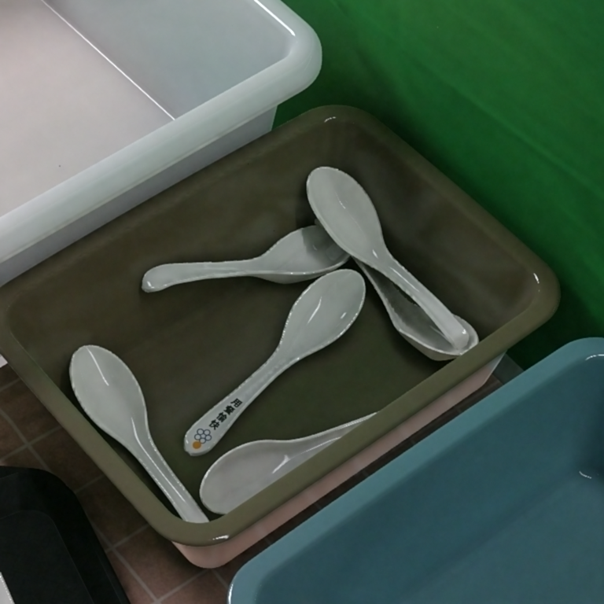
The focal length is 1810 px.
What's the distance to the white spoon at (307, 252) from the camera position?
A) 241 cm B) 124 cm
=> B
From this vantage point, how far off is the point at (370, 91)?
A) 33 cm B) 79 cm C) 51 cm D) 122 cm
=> D
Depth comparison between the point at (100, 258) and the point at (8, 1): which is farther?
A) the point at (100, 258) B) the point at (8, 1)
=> B
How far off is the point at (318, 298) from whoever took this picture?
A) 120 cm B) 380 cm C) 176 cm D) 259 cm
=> A
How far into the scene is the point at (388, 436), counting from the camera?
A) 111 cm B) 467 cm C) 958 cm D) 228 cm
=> A
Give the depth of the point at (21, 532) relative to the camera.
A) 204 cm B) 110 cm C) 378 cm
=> B
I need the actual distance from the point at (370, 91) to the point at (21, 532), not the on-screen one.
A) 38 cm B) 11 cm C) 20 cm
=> A
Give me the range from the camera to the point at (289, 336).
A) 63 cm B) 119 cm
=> B
